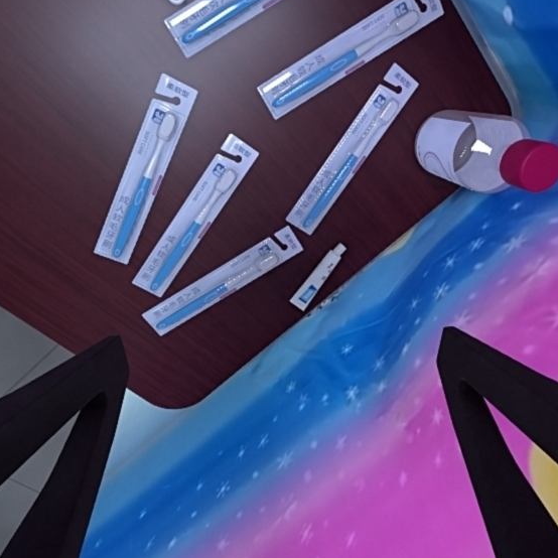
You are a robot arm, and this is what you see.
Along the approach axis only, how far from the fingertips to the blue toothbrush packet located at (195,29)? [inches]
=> 15.2
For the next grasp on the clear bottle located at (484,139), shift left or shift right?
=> right
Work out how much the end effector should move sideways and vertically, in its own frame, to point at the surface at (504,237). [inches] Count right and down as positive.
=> (8.0, 3.6)
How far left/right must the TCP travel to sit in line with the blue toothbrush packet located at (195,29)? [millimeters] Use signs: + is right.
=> -86
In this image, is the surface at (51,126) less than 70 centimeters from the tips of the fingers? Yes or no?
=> Yes.
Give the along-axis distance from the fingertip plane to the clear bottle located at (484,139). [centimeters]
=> 30.1
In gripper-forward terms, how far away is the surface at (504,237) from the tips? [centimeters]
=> 23.7
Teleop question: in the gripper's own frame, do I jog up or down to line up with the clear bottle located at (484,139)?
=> down
